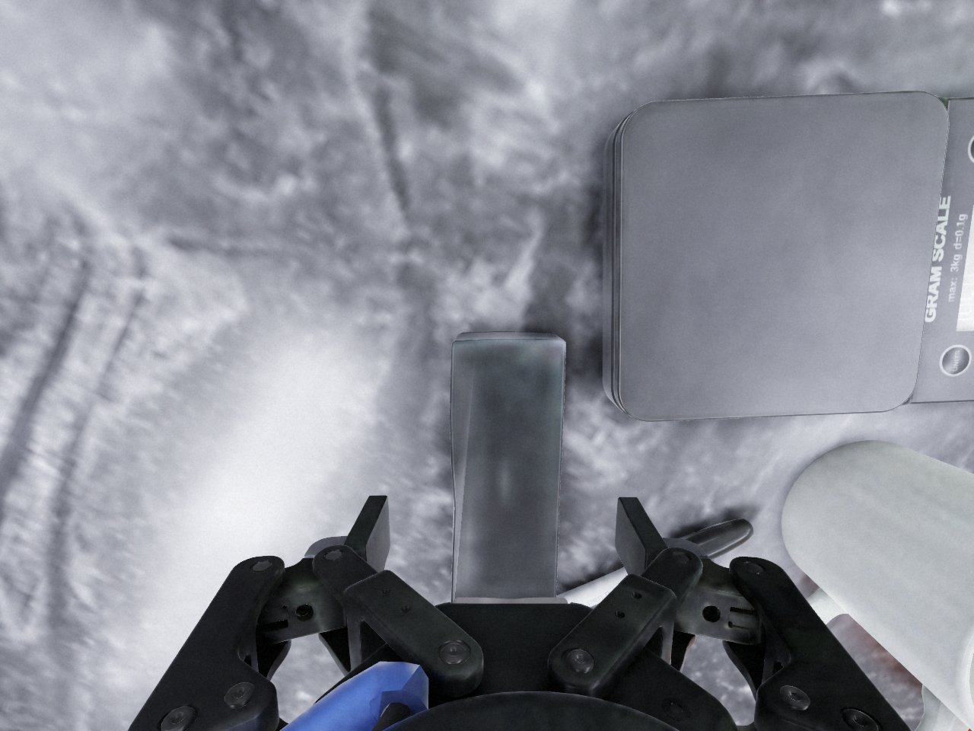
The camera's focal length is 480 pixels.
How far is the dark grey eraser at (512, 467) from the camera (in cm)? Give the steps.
Actual size ≈ 4.8 cm
Edge pixels: (451, 466), (561, 469)
Apparent size = sqrt((561 - 451)^2 + (469 - 466)^2) = 110 px
Depth = focal length * actual size / apparent size = 480 * 4.8 / 110 = 20.9 cm
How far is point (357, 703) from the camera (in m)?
0.081
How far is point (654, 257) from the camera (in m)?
0.194
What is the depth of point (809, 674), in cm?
9.8
